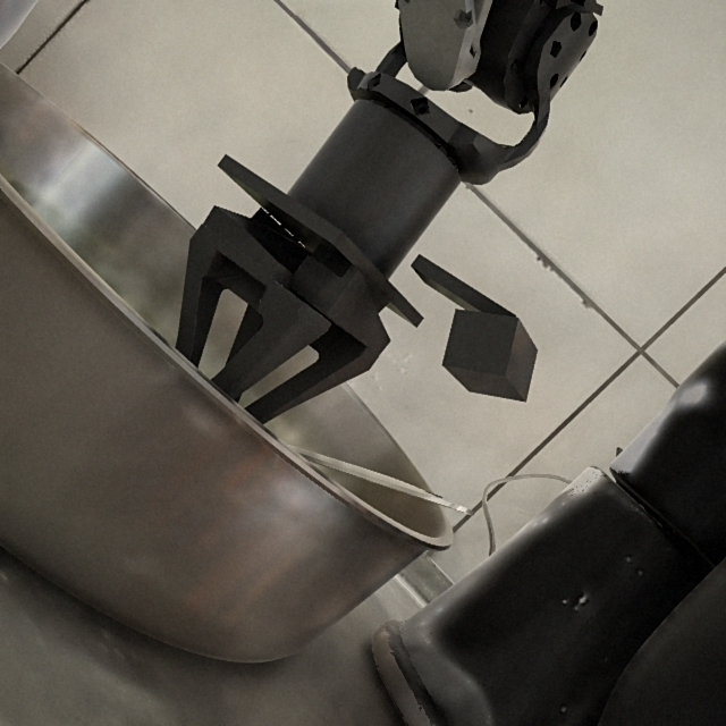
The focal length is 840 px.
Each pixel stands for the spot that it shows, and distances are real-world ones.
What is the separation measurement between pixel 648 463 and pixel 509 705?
0.559 ft

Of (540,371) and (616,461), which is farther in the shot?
(540,371)

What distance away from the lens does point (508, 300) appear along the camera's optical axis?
800mm

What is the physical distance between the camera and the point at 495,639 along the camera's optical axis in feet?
1.69

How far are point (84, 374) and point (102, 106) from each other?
0.65 meters

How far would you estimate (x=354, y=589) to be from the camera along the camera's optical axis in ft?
1.32

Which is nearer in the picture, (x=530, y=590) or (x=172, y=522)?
(x=172, y=522)

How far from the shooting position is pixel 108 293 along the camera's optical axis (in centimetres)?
28.8

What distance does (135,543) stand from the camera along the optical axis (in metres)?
0.32

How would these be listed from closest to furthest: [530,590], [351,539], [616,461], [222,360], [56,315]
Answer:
[56,315] < [351,539] < [530,590] < [616,461] < [222,360]

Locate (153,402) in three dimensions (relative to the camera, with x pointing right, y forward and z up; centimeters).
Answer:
(-7.5, 30.3, -1.4)

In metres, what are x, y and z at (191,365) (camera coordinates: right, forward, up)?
(-0.061, 0.297, -0.001)

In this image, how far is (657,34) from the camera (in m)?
0.79

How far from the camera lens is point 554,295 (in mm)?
795

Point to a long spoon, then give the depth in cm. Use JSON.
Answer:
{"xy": [380, 479], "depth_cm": 31.2}

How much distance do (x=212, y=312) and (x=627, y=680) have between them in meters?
0.28

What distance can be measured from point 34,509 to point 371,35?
65.5 centimetres

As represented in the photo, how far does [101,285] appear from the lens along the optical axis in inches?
11.34
